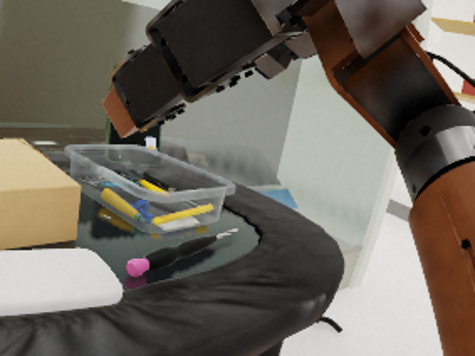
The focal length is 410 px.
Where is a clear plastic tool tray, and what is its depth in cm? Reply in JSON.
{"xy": [202, 195], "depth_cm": 35.5}
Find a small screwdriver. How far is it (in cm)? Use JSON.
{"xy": [135, 271], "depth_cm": 26.7}
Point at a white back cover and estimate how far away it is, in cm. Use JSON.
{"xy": [86, 277], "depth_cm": 23.5}
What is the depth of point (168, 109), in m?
0.196
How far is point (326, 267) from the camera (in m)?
0.333
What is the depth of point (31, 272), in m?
0.225
